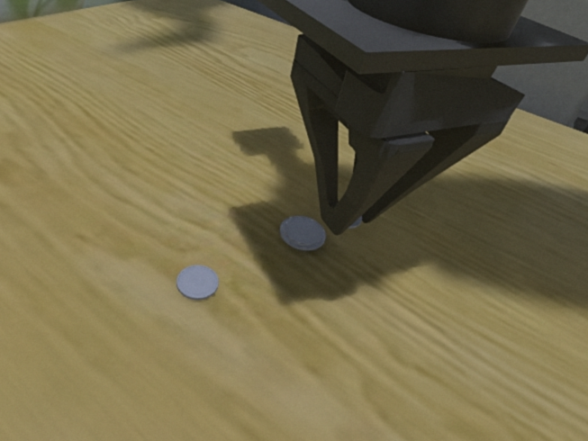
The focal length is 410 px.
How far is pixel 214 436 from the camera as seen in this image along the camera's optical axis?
144 millimetres

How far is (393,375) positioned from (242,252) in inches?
3.53

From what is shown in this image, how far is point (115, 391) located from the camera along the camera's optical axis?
14.7 cm

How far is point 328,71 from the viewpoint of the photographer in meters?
0.151

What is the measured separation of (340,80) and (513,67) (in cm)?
41.2

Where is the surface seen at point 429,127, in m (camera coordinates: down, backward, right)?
(-0.031, -0.141, 0.044)

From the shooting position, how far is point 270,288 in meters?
0.197

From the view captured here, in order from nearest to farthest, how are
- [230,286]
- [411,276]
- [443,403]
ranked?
[443,403], [230,286], [411,276]

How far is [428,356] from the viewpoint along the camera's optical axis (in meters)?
0.188

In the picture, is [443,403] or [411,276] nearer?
[443,403]

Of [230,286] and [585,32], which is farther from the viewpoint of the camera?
[585,32]

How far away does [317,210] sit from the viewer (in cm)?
24.8

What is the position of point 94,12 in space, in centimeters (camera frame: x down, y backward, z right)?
(-23.1, -42.9, -22.1)

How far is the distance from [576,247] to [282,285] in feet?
0.632

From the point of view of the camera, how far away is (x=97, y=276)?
0.181 metres

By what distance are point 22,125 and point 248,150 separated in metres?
0.151

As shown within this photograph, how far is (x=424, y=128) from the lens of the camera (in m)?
0.140

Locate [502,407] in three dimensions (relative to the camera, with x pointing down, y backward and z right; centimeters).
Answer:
(7.6, -17.8, 8.4)

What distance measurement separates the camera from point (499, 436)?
6.62 inches

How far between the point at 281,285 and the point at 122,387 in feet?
0.273

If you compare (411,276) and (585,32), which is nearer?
(411,276)

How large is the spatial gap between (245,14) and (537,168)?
37.4 centimetres

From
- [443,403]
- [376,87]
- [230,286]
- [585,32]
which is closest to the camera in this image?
[376,87]
